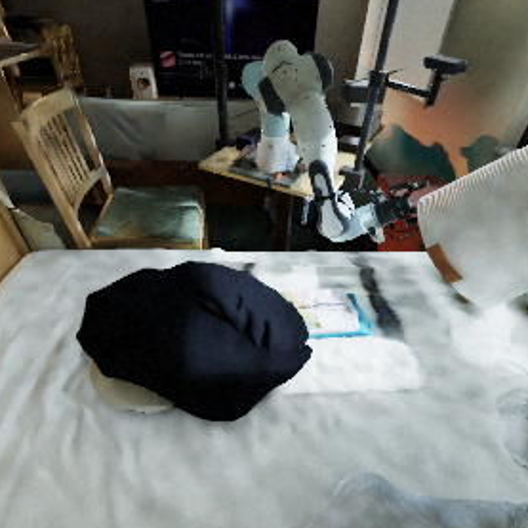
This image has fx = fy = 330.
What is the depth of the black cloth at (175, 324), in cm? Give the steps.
Actual span ≈ 50.2 cm
Edges: (97, 289), (293, 377)
Span in the image = √((293 - 97)² + (377 - 289)²) = 215 px
Distance = focal length × actual span / span in the image = 330 × 50.2 / 215 = 77.1 cm
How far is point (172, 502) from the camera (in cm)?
61.8
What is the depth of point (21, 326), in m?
0.913
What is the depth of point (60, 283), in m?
1.044
